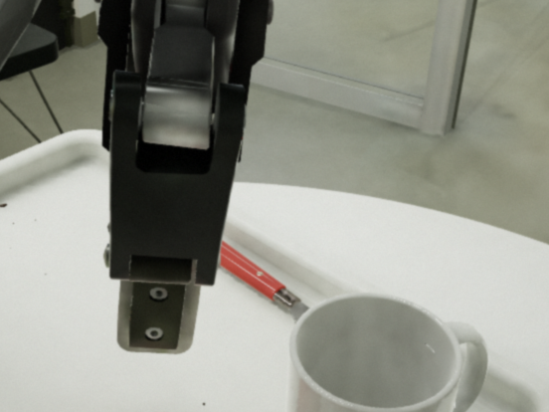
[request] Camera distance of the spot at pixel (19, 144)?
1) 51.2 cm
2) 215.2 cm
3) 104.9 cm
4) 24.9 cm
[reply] 2
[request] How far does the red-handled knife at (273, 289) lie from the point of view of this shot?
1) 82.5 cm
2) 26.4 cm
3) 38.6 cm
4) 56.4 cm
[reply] 4
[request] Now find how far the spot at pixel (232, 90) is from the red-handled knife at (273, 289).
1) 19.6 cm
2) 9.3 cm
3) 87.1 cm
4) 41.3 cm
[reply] 4
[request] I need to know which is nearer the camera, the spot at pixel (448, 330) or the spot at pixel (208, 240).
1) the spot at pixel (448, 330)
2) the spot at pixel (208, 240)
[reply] 2
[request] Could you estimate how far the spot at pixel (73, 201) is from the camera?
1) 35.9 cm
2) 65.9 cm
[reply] 2
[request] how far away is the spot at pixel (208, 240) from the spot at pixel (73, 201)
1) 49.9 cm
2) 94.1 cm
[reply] 1
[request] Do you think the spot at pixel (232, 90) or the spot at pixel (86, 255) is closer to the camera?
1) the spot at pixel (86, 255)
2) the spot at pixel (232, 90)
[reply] 2
